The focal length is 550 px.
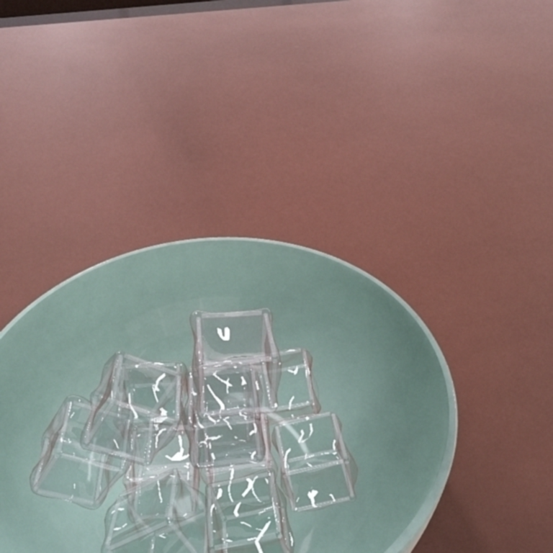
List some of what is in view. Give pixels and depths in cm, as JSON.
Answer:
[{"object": "clear ice cubes", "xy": [247, 375], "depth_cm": 14.3}, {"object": "ice cube", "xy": [152, 406], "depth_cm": 15.4}]

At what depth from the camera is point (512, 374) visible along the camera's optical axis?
0.236m

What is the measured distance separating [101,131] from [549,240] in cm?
33.1

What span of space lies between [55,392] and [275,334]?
0.270ft

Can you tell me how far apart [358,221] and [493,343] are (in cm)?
11.4

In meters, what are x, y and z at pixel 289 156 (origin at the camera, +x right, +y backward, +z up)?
(0.010, -0.400, 0.086)

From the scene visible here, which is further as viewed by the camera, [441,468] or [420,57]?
[420,57]

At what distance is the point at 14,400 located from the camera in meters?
0.171

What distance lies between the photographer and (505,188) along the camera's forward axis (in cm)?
36.2

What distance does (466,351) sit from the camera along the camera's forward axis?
0.246 metres

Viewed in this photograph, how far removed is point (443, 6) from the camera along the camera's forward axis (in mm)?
763

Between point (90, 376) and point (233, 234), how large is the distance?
0.142 m

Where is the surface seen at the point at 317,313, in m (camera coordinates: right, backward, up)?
(0.016, -0.210, -0.014)

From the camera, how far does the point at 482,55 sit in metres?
0.587

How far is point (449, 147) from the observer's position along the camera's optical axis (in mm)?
411

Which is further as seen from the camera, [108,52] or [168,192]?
[108,52]

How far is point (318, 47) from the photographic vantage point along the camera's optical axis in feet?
2.009
